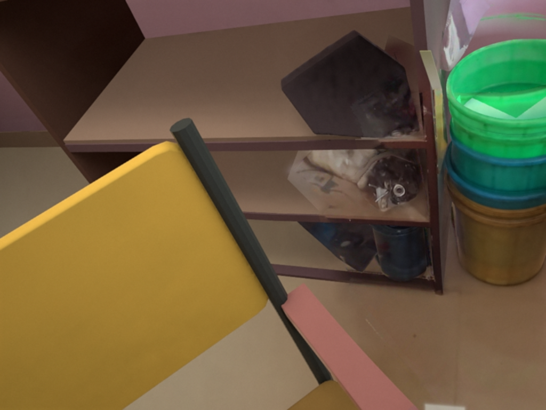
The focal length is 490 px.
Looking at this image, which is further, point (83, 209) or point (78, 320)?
point (78, 320)

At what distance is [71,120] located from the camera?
1.266 metres

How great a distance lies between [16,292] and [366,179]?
0.837m

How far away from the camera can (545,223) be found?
103.9 centimetres

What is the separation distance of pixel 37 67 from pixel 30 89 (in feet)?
0.196

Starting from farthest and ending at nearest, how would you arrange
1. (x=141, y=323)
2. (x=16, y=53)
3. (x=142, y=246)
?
(x=16, y=53), (x=141, y=323), (x=142, y=246)

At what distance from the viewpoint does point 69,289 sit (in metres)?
0.484

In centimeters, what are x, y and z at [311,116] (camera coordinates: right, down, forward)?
(7.2, -16.7, 92.0)

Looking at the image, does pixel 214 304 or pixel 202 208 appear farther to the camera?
pixel 214 304

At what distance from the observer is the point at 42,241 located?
453 millimetres

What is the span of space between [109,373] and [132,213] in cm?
19.6

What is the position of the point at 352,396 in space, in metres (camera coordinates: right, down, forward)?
(0.082, 0.198, 0.503)

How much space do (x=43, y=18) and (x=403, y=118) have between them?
89.1 cm

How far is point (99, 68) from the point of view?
4.428 feet

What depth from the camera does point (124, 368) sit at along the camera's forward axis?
0.552 metres

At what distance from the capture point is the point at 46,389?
51.8cm

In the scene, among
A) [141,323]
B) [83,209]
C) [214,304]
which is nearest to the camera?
[83,209]

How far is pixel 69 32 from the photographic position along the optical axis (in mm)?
1249

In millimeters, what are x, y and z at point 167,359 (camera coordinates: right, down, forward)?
(-124, 181, 575)

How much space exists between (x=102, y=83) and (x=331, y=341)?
1094mm

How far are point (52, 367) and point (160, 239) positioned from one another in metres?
0.176

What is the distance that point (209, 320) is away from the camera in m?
0.579

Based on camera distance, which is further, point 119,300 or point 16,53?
point 16,53
